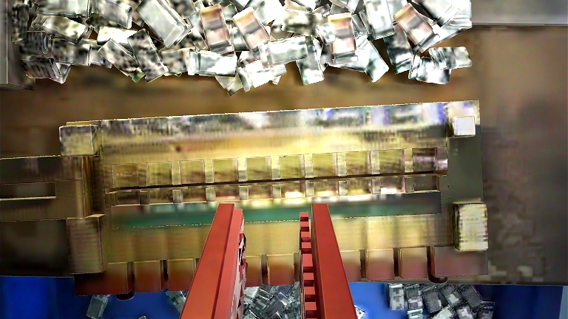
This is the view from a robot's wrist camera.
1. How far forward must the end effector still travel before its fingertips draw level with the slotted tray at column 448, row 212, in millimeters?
About 39 millimeters, forward only.
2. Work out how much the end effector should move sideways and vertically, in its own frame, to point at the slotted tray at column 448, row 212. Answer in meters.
The gripper should go 0.06 meters right and 0.02 meters down.
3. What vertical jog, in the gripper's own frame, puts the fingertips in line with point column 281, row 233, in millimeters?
The up/down move of the end effector in its own frame that lines it up with point column 281, row 233 is 24 millimeters down.
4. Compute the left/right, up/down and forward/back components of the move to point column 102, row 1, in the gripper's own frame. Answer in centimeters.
The TCP reaches point column 102, row 1 after a tool-frame translation of 6 centimeters left, 5 centimeters up and 7 centimeters forward.
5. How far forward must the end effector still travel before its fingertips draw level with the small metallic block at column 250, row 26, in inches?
Something like 3 inches.
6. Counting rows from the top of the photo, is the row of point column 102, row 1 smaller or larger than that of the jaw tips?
The row number is smaller for point column 102, row 1.
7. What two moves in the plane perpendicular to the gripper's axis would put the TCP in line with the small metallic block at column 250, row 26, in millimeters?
To line the gripper up with the small metallic block at column 250, row 26 in its own frame, it should move 9 millimeters left and 42 millimeters up.
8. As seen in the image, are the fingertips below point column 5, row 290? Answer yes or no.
No.
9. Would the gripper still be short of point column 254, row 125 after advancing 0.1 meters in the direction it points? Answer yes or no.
no
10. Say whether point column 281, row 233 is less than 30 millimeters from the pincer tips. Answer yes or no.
no
